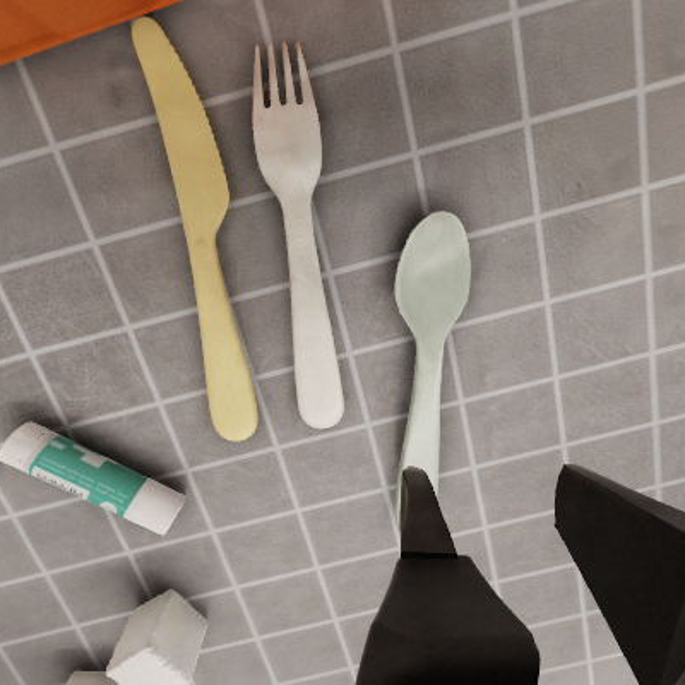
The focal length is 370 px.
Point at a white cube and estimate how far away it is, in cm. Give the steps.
Position in the image: (165, 644)
Endpoints: (125, 627), (196, 660)
Size in pixels = sqrt((196 - 125)^2 + (660 - 627)^2) = 78 px
Actual size: about 4.1 cm
Depth = focal length * actual size / size in pixels = 370 * 4.1 / 78 = 19.4 cm
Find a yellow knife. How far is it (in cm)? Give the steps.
Position in the image: (199, 189)
Endpoints: (162, 29), (248, 438)
Size in pixels = sqrt((248 - 162)^2 + (438 - 29)^2) = 418 px
Actual size: about 16.8 cm
Depth = focal length * actual size / size in pixels = 370 * 16.8 / 418 = 14.9 cm
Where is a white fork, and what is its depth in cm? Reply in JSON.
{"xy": [300, 144], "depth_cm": 13.8}
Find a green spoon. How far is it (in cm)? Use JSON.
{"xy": [423, 293], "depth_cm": 16.3}
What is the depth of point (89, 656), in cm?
21.4
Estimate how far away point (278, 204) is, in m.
0.157
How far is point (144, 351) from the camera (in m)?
0.170
